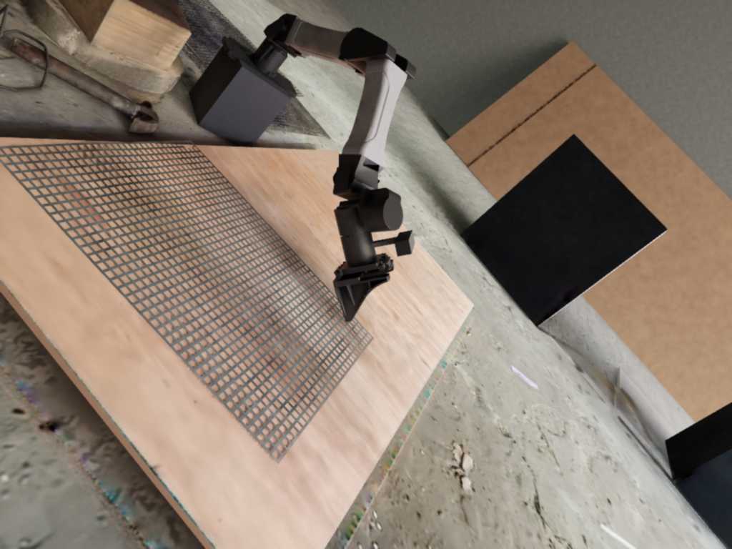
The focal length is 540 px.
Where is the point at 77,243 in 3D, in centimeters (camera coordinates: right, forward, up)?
(-35.2, 65.7, 3.8)

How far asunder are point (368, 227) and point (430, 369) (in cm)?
37.0

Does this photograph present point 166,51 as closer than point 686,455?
Yes

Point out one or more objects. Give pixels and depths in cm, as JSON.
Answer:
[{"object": "plywood board", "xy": [252, 505], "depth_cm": 58.5}, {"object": "hammer", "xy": [62, 71], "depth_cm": 95.9}, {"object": "grey metal mesh sheet", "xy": [212, 357], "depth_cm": 69.0}]

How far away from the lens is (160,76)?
116.0cm

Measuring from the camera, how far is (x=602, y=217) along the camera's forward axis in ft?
6.76

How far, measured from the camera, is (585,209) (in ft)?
6.84

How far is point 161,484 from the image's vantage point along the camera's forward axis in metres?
0.53

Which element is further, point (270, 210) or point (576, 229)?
point (576, 229)

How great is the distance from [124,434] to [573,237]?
1920 mm

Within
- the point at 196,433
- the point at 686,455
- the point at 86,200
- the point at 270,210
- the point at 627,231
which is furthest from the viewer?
the point at 686,455

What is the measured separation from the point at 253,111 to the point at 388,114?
420 millimetres

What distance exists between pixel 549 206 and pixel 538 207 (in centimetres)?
4.2

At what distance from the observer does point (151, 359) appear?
0.62 meters

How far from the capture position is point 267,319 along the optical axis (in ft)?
2.73

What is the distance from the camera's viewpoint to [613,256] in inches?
80.60

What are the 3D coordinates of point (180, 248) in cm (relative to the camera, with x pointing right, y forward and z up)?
(-27.3, 79.3, 3.8)

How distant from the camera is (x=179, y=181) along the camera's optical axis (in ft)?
3.00
